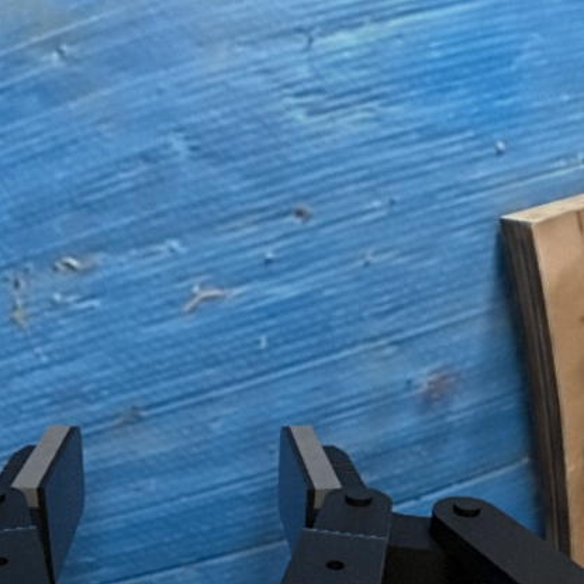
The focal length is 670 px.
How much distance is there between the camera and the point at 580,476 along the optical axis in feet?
0.656

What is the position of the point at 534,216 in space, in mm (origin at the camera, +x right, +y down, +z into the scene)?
(72, -23, 192)

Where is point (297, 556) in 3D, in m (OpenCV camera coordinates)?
(0.001, 0.035, 0.084)

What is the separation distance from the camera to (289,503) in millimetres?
139

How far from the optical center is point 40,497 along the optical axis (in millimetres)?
112

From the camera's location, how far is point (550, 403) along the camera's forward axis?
20.2 cm

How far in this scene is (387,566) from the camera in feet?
0.351

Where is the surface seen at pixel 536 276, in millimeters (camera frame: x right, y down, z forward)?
(72, -5, 191)

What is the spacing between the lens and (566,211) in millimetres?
186

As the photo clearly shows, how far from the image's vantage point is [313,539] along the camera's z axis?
8.9 centimetres

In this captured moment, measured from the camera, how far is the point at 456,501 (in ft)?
0.358

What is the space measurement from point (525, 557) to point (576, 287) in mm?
115

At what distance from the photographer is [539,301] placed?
0.634 feet
